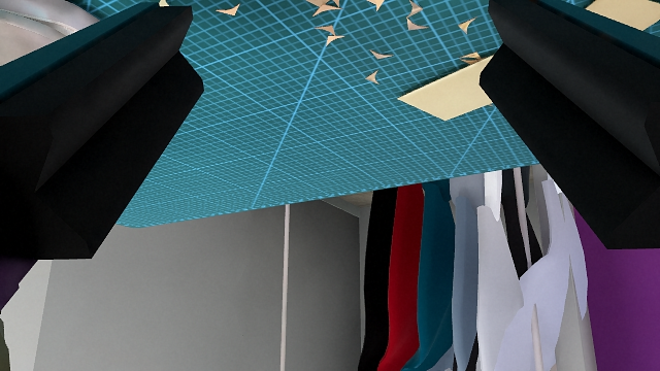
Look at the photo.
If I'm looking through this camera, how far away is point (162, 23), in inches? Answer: 3.9
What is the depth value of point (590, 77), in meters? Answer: 0.070
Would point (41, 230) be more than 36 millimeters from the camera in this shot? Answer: yep
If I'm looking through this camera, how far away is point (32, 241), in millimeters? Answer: 66
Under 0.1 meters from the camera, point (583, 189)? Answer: yep
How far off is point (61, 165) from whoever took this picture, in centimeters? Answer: 6.8
